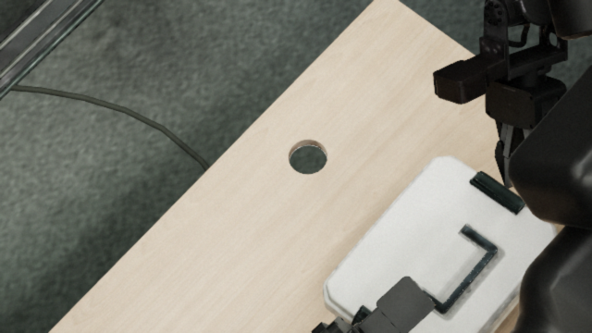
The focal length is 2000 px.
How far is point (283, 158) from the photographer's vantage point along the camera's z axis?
251.0cm

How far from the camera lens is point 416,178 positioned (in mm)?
2334

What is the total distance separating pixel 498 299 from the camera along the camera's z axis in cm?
226.1

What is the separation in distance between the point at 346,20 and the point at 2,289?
72.7 centimetres

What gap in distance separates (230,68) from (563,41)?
1.109 meters

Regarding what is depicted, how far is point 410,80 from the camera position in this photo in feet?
8.377

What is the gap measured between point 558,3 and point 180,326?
2.026ft

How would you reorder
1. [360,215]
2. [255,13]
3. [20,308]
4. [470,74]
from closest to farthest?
[470,74] → [360,215] → [20,308] → [255,13]

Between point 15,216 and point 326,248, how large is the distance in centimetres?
88.7

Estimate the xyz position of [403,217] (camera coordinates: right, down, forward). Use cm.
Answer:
(12.5, 5.9, 231.2)

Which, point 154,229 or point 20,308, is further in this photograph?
point 20,308

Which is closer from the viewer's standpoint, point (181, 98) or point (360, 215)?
point (360, 215)

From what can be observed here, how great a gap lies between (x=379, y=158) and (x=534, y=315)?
0.860 m

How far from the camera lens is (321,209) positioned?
247.7 centimetres

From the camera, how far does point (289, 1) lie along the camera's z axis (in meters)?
3.361

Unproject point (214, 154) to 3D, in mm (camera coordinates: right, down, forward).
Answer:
(-132, -20, 3233)

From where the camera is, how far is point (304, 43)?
332.2cm

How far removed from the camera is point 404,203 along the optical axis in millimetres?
2319

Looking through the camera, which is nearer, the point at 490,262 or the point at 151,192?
the point at 490,262

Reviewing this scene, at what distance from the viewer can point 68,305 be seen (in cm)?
312.0

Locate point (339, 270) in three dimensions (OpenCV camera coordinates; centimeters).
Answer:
(5.0, 11.9, 228.4)

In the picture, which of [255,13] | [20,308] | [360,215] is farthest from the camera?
[255,13]

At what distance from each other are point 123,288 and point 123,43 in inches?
37.99
